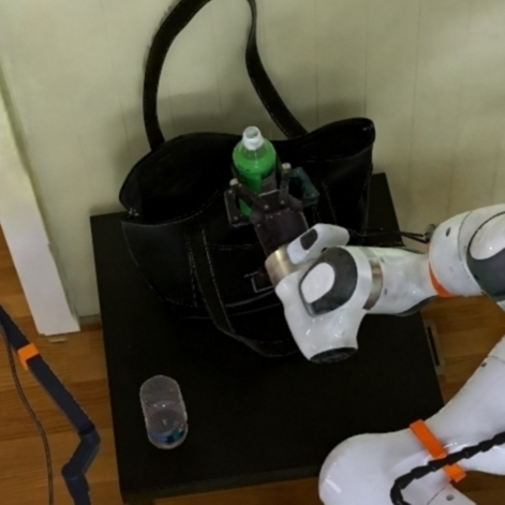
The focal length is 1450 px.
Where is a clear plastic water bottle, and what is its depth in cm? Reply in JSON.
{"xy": [165, 433], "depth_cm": 233.5}
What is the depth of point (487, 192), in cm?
281.2
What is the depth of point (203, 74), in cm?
244.0
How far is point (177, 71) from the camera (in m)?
2.427
